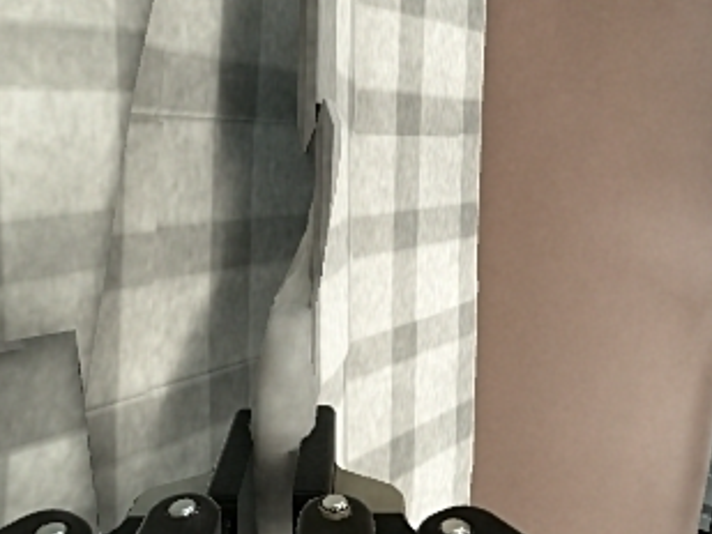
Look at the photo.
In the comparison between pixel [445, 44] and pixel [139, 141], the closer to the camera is pixel [139, 141].
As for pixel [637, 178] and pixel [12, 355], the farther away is pixel [637, 178].
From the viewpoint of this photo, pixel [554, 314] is 36 cm away.
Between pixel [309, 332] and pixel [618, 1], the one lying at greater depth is pixel [618, 1].
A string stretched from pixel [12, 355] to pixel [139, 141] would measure 5 cm.
